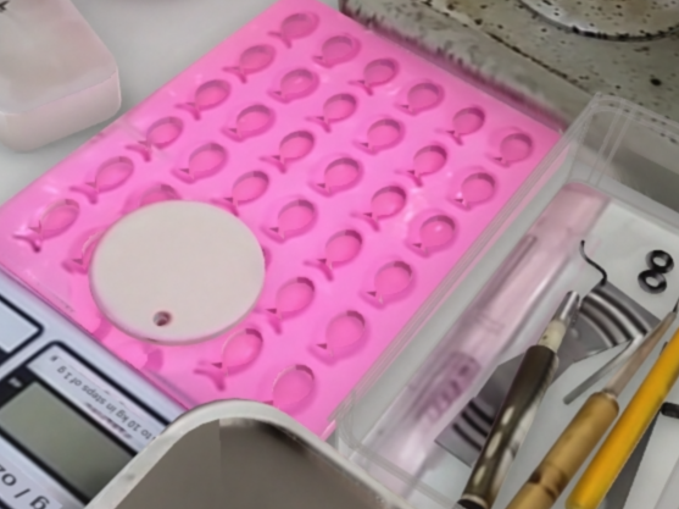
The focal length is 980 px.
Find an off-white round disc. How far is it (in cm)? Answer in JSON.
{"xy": [177, 278], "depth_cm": 35.7}
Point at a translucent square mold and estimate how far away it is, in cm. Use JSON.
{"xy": [63, 93], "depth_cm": 40.0}
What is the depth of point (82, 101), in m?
0.407
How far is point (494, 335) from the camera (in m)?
0.363
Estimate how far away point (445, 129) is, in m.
0.415
